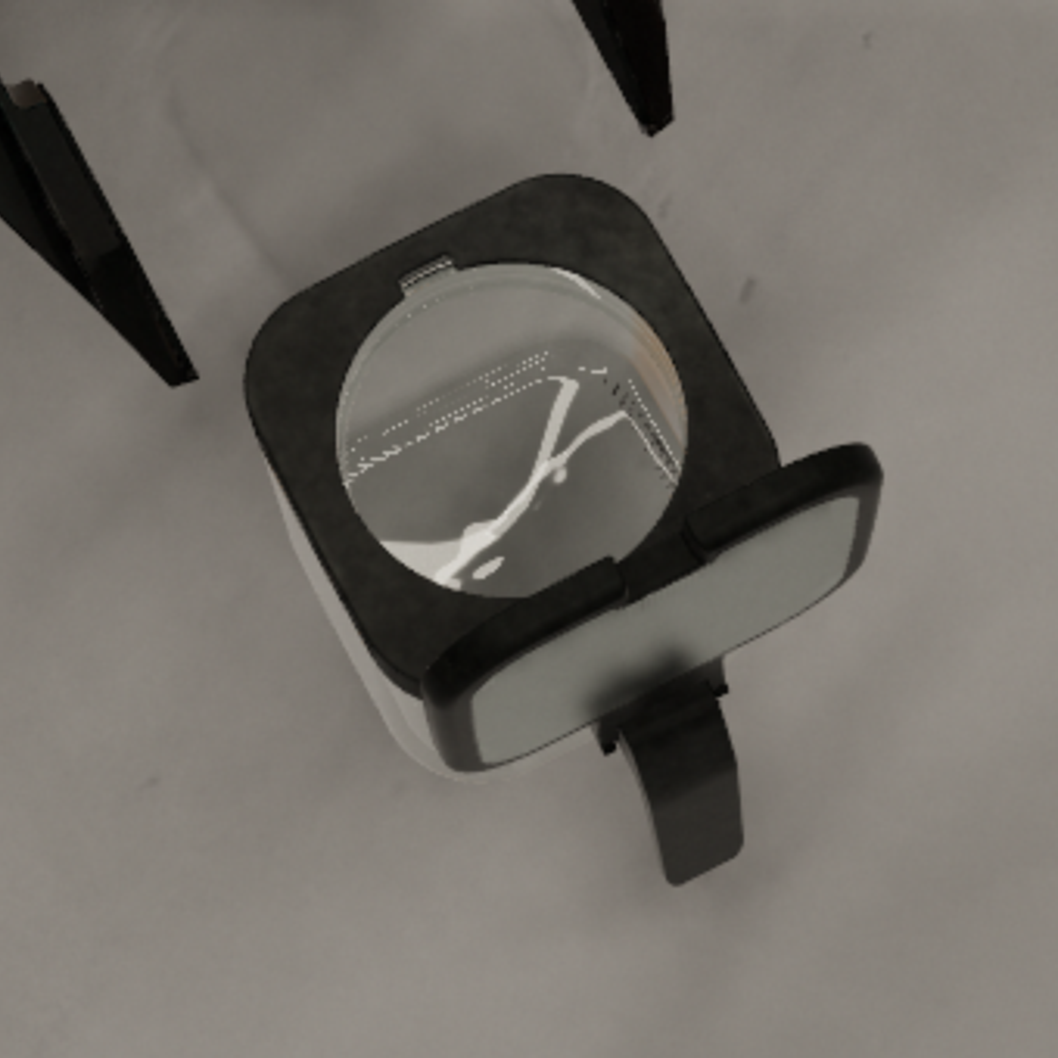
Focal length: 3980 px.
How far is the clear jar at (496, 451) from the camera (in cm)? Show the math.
Real size ≈ 9.5 cm
Opposite edges: (328, 277), (728, 692)
Apparent size = √((728 − 328)² + (692 − 277)²) = 576 px
Distance from the camera = focal length × real size / apparent size = 3980 × 9.5 / 576 = 65.6 cm
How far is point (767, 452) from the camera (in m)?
0.65
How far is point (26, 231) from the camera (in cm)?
62.3
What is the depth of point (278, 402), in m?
0.65
